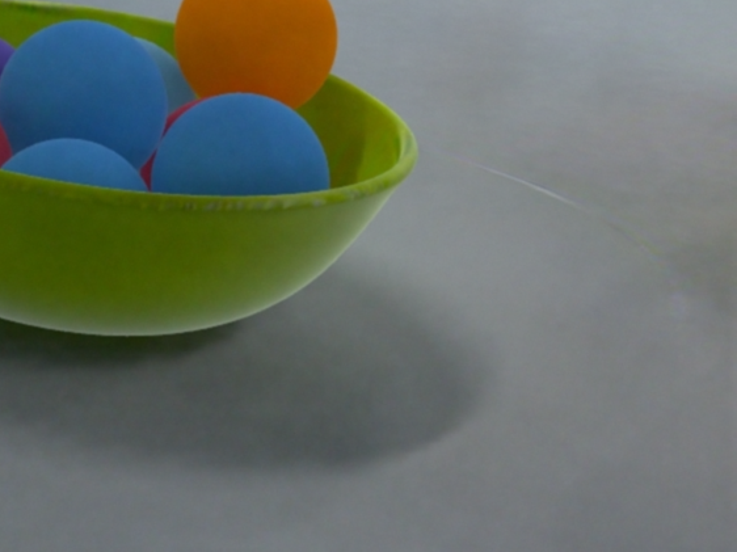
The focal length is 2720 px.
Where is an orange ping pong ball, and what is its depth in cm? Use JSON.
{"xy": [235, 16], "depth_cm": 64.0}
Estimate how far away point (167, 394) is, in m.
0.592
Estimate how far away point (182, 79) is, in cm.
65.9
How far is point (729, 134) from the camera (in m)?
0.865
